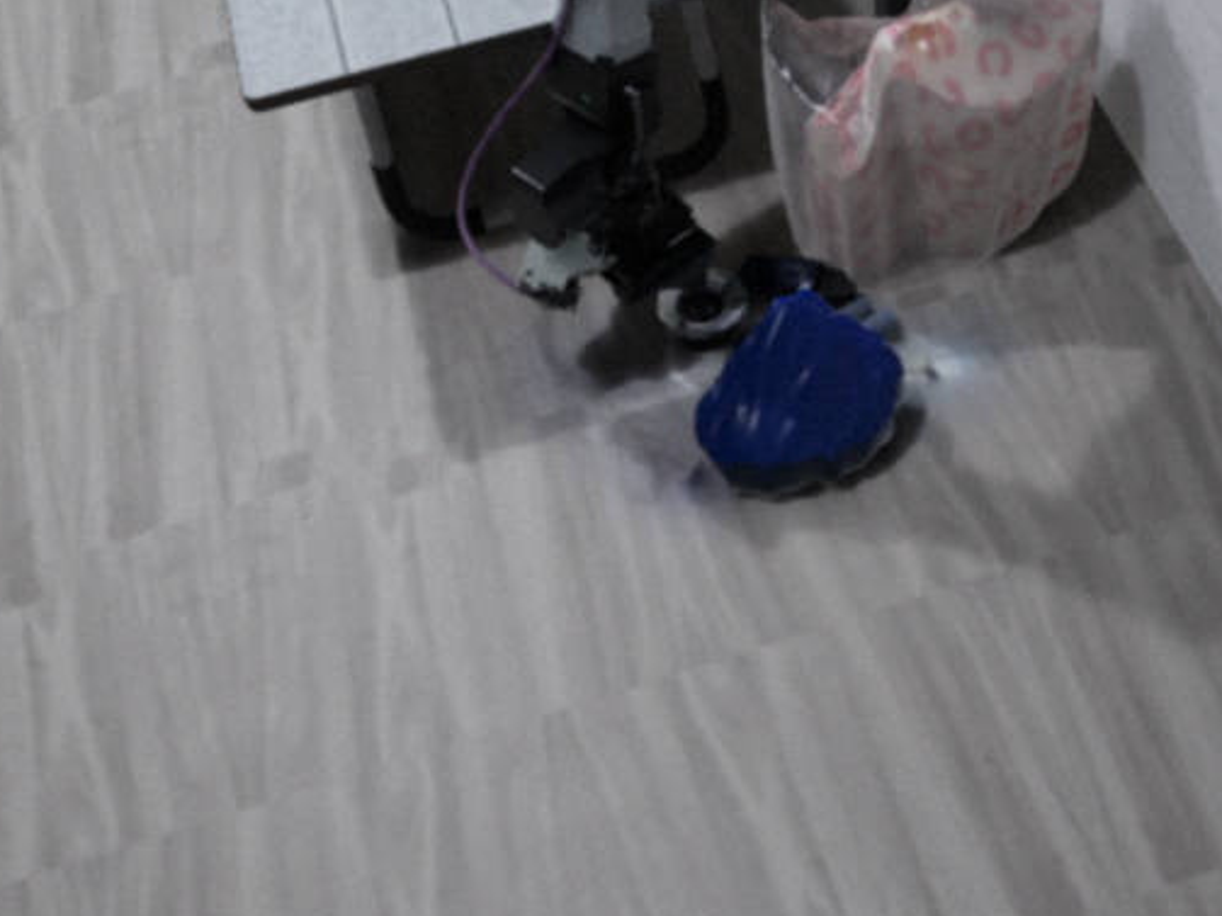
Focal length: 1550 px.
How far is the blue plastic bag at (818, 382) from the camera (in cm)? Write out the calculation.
True span: about 17.9 cm
Edge pixels: (744, 490), (860, 323)
Span in pixels = sqrt((860 - 744)^2 + (490 - 323)^2) = 203 px
Distance = focal length * true span / span in pixels = 1550 * 17.9 / 203 = 136.7 cm
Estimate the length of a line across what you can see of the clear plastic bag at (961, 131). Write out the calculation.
True span: about 30.1 cm
Edge pixels: (772, 150), (1087, 120)
Span in pixels = sqrt((1087 - 772)^2 + (150 - 120)^2) = 316 px
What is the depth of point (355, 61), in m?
1.289
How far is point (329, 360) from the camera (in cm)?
150.2
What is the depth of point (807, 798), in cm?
123.7
